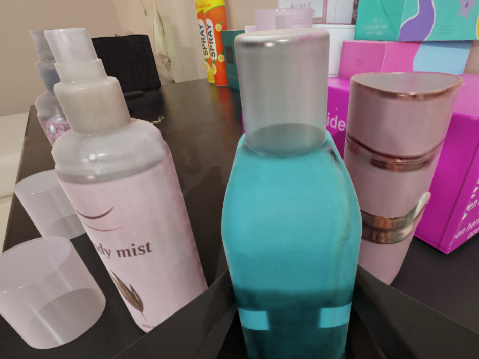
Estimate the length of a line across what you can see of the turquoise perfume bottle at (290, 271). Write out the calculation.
True span ≈ 3.1 cm
Endpoints: (230, 274), (356, 268)
Span in the image = sqrt((356 - 230)^2 + (274 - 268)^2) = 126 px
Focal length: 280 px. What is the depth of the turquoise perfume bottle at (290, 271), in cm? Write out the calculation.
Depth = focal length * true span / span in the image = 280 * 3.1 / 126 = 6.9 cm
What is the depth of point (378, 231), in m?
0.171
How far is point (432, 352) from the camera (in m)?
0.050
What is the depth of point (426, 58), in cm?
30.3
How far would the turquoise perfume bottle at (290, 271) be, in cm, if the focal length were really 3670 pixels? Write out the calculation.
Depth = focal length * true span / span in the image = 3670 * 3.1 / 126 = 90.3 cm
